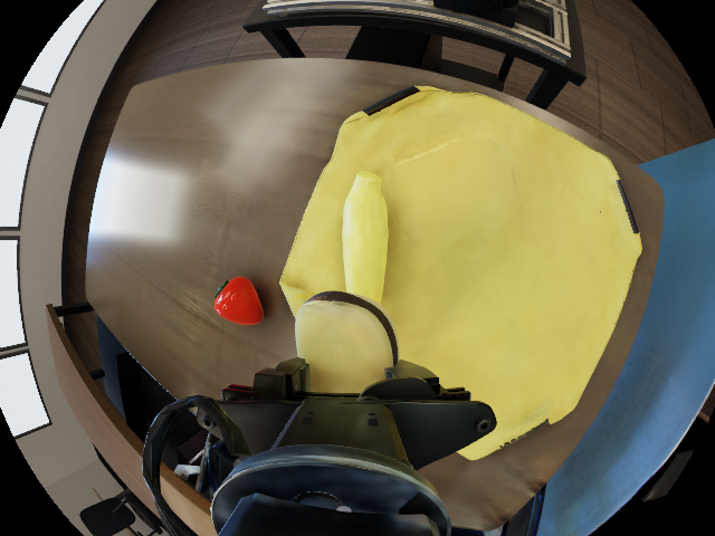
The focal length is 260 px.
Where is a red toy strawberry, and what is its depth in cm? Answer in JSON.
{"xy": [230, 295], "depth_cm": 19.4}
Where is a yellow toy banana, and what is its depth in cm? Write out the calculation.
Position in the image: (363, 266)
Opposite edges: (342, 235), (387, 238)
Size in the image = √((387 - 342)² + (238 - 235)²) = 45 px
True size ≈ 3.1 cm
Distance = focal length × true size / size in the image = 260 × 3.1 / 45 = 17.9 cm
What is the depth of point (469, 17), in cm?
16.6
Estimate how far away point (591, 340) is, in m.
0.160
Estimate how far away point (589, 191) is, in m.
0.156
